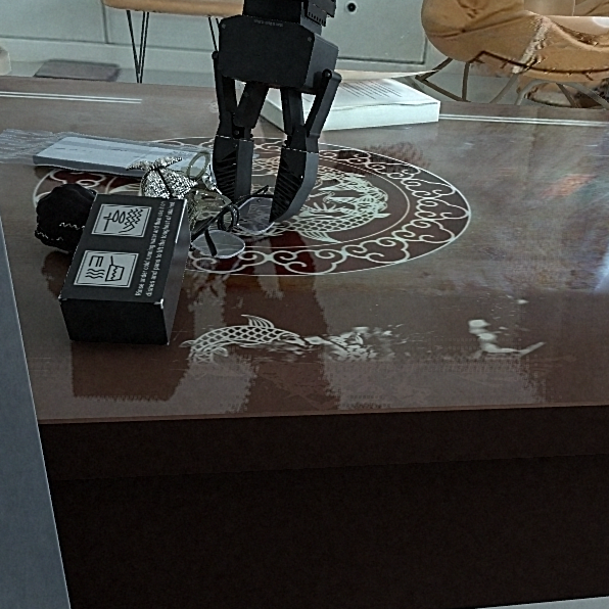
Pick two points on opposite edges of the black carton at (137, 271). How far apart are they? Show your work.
Physical size: about 6.7 cm
Edges: (72, 258), (181, 281)
Apparent size = sqrt((181 - 72)^2 + (281 - 258)^2) = 111 px
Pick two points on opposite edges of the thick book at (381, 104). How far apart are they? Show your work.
Physical size: about 6.2 cm
Edges: (381, 71), (381, 125)
Apparent size = 125 - 71 = 54 px
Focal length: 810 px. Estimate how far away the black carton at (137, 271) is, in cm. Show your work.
Distance = focal length * physical size / apparent size = 810 * 6.7 / 111 = 48.9 cm
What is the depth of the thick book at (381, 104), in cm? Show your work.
Distance = focal length * physical size / apparent size = 810 * 6.2 / 54 = 93.0 cm
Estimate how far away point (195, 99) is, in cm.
99.4
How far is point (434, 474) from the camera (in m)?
0.547
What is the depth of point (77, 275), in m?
0.484
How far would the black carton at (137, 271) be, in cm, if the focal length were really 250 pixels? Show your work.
Distance = focal length * physical size / apparent size = 250 * 6.7 / 111 = 15.1 cm
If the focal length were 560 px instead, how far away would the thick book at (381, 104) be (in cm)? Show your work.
Distance = focal length * physical size / apparent size = 560 * 6.2 / 54 = 64.3 cm
